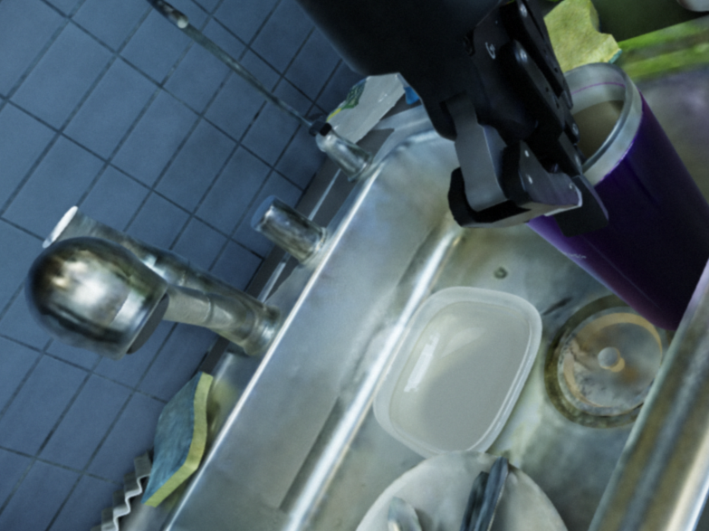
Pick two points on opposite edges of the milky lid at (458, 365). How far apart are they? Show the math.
Physical size ≈ 15.1 cm
Edge pixels: (416, 452), (496, 291)
Size in pixels = √((496 - 416)² + (452 - 291)²) = 180 px
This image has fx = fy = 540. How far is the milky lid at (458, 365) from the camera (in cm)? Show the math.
Distance = focal length · physical size / size in pixels = 540 · 15.1 / 180 = 45.3 cm
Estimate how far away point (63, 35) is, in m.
0.520
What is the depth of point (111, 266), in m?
0.267
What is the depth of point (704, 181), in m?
0.357
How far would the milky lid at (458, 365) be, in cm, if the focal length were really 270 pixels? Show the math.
Distance = focal length · physical size / size in pixels = 270 · 15.1 / 180 = 22.6 cm
